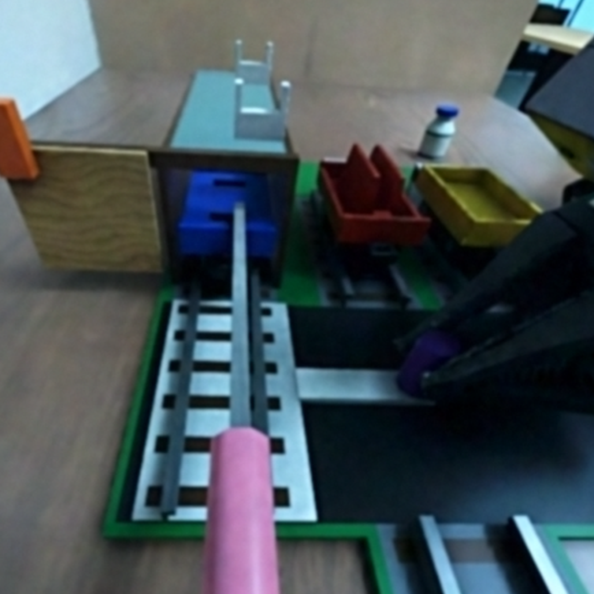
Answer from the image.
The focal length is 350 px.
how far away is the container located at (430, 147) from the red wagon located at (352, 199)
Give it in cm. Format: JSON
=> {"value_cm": 30.0}
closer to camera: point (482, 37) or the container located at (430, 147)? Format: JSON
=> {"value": "container located at (430, 147)"}
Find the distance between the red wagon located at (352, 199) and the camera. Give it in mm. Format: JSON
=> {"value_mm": 273}
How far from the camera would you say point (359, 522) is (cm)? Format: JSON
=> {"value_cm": 13.3}
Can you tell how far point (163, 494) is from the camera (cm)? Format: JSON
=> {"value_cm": 11.6}
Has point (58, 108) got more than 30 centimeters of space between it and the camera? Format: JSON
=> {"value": true}
